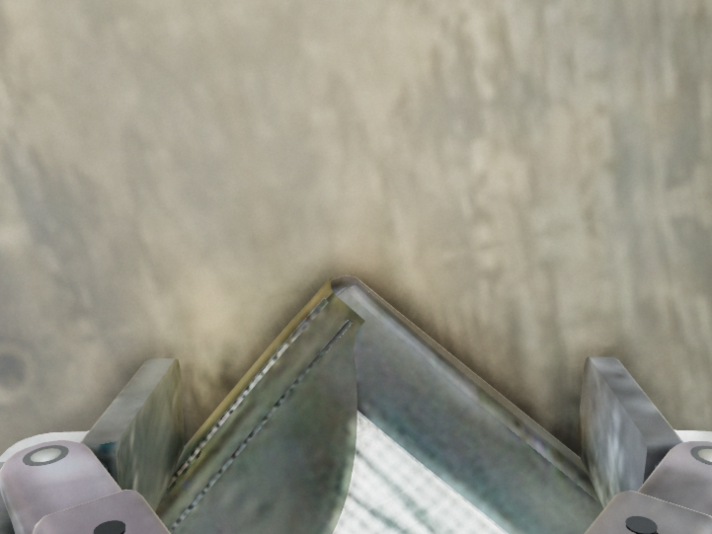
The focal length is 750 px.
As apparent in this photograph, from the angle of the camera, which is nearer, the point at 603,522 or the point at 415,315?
the point at 603,522

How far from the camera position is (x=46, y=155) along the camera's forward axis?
14.8cm

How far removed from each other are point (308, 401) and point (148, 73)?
69 millimetres

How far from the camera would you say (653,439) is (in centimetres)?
11.2

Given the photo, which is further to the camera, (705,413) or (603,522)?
(705,413)

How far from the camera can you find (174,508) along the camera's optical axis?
0.477 feet

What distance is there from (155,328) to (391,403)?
0.053 meters

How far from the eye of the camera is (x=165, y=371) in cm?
14.1

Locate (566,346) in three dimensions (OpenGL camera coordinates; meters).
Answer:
(0.044, -0.017, -0.155)

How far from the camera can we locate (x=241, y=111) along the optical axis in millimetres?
144

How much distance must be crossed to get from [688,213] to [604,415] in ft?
0.146

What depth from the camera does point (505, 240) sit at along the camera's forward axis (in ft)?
0.489

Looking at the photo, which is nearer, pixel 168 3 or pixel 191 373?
pixel 168 3

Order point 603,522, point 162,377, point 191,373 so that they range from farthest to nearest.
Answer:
point 191,373 > point 162,377 > point 603,522

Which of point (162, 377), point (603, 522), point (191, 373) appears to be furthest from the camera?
point (191, 373)

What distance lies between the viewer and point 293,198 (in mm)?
149

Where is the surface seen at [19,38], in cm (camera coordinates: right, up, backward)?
(-6.4, 4.4, -14.2)

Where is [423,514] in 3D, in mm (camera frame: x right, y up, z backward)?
(13, -47, -142)

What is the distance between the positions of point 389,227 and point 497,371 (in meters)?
0.038

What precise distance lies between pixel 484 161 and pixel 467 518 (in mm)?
68

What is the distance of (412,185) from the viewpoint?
147 millimetres

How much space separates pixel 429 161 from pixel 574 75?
0.105 feet

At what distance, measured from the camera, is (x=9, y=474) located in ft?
0.336
